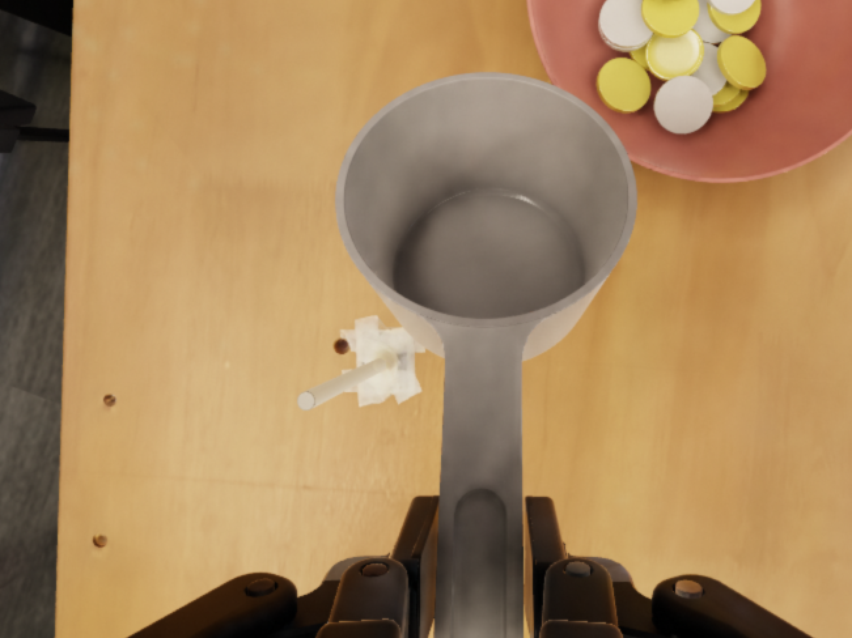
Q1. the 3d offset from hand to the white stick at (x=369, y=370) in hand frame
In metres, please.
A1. Left: 0.061 meters / up: 0.012 meters / forward: 0.158 meters.

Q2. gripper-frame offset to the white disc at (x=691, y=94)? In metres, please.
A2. Right: 0.100 meters / up: 0.150 meters / forward: 0.160 meters.

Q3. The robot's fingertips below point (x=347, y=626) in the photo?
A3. No.

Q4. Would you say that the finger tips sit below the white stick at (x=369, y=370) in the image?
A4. Yes.

